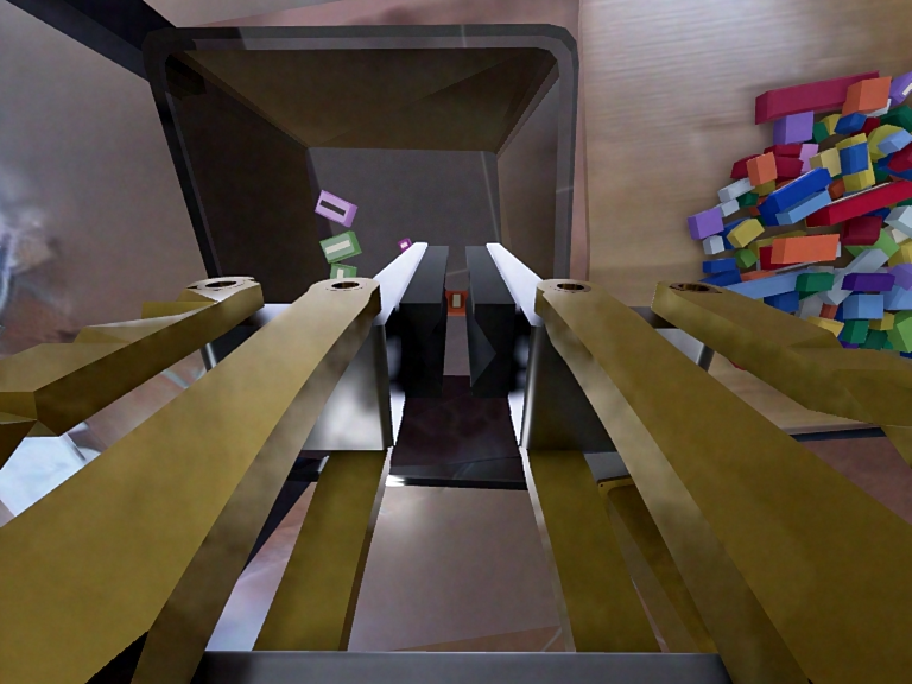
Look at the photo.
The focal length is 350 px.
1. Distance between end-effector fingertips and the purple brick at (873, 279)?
Around 29.0 cm.
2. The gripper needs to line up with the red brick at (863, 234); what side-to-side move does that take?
26.6 cm right.
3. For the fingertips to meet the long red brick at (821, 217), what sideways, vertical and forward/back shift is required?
23.6 cm right, 1.1 cm up, 11.4 cm forward.
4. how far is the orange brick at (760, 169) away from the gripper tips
Around 22.4 cm.
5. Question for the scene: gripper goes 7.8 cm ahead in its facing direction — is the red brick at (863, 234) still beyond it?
Yep.
